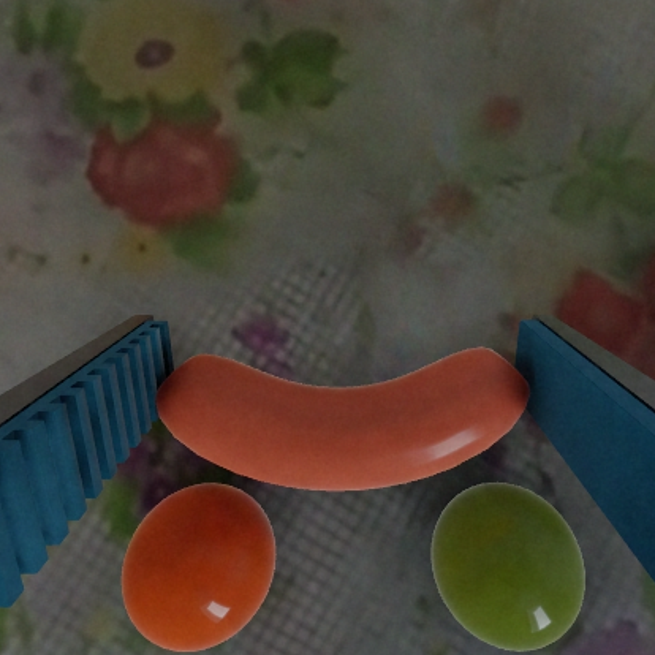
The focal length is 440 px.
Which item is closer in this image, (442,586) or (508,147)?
(442,586)

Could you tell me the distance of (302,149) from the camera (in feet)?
0.43

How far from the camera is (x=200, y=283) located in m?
0.13

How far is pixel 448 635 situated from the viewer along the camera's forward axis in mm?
117

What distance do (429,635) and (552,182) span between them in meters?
0.13

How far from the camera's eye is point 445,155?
0.13 meters

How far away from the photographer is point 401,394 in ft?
0.26

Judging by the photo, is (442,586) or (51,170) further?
(51,170)

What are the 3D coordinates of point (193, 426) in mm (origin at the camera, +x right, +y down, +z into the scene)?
(-23, 17, 79)

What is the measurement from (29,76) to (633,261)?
18.9cm

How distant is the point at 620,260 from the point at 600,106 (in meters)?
0.04

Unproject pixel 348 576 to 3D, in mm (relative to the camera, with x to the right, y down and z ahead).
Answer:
(6, 65, 120)

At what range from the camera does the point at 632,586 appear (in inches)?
4.54

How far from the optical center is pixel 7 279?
133 mm

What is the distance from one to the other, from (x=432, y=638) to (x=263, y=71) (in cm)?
16.6

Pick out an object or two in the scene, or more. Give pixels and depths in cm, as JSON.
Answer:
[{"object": "green ball", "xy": [489, 559], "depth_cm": 8.9}, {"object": "orange ball", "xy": [200, 538], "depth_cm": 9.4}]

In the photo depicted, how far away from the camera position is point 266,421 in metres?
0.08
